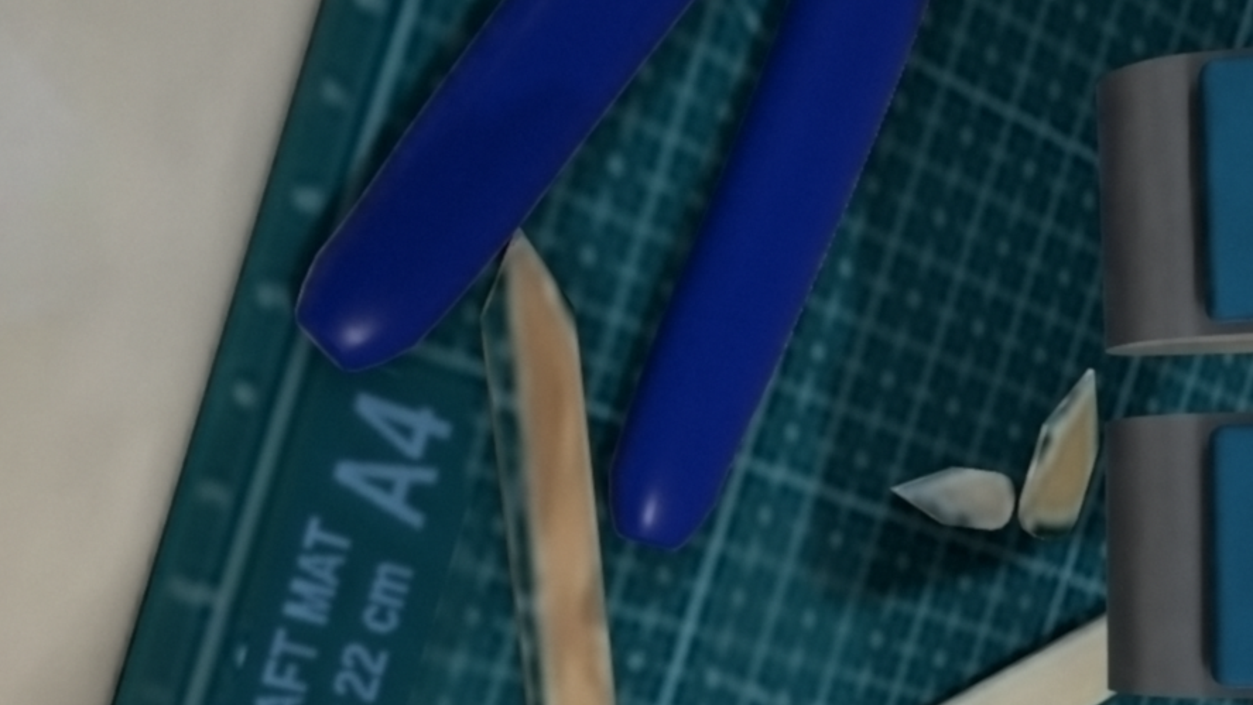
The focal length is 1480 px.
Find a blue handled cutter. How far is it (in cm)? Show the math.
Position in the image: (718, 284)
Edge pixels: (728, 154), (848, 199)
Apparent size = sqrt((848 - 728)^2 + (199 - 154)^2) = 128 px
Physical size ≈ 1.4 cm
Distance from the camera = focal length * physical size / apparent size = 1480 * 1.4 / 128 = 16.2 cm
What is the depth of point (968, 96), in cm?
17.4
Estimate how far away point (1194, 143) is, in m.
0.127
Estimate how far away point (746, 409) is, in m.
0.158
